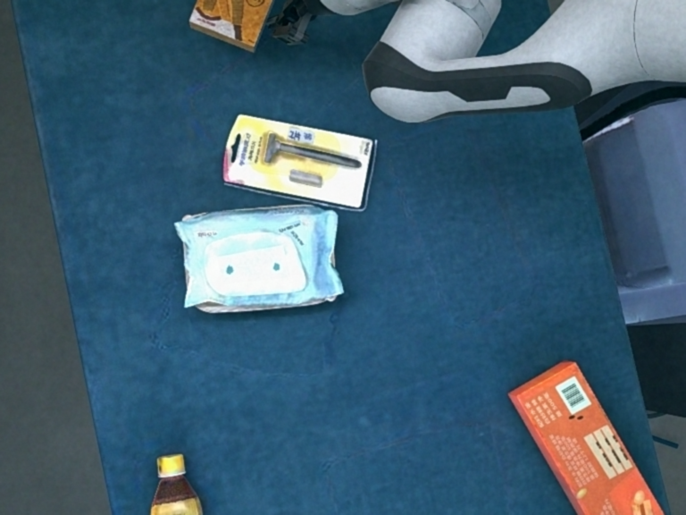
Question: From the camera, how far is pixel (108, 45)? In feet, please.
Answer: 4.1

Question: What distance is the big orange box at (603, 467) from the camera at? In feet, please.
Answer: 3.9

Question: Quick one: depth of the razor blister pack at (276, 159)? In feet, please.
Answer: 4.1

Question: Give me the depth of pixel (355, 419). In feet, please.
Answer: 4.0

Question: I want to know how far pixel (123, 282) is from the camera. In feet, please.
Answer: 4.1

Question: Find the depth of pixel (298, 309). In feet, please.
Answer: 4.1

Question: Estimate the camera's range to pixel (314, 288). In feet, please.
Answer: 3.8

